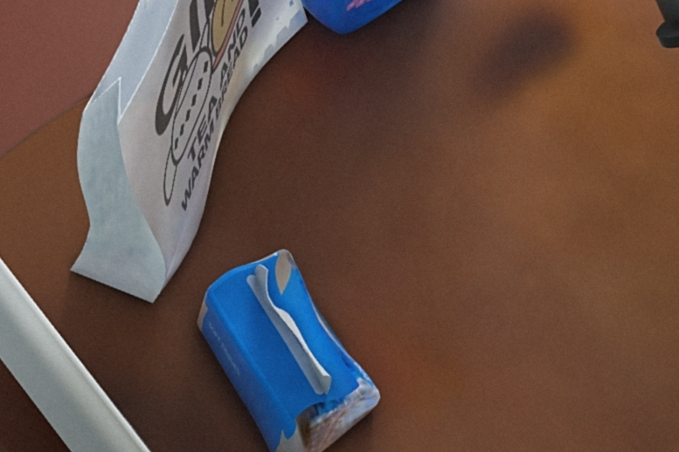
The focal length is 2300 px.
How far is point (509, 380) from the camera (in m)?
1.747
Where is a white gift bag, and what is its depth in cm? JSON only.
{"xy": [150, 180], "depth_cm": 158.3}
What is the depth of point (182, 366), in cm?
174.6
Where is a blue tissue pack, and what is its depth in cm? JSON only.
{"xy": [270, 295], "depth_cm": 169.5}
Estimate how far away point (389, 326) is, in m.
1.763
